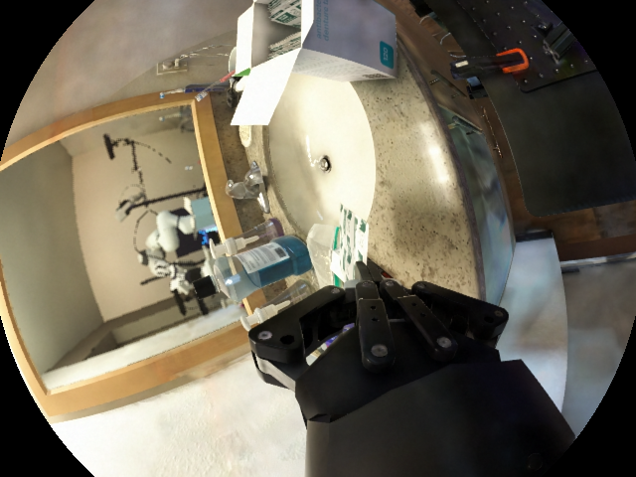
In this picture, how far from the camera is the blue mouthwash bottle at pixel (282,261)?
47.1 cm
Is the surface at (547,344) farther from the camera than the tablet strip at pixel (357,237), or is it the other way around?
The surface at (547,344)
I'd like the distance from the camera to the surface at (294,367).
7.7 cm
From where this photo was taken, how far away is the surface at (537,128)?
15.8 cm
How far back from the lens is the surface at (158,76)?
49.4 cm
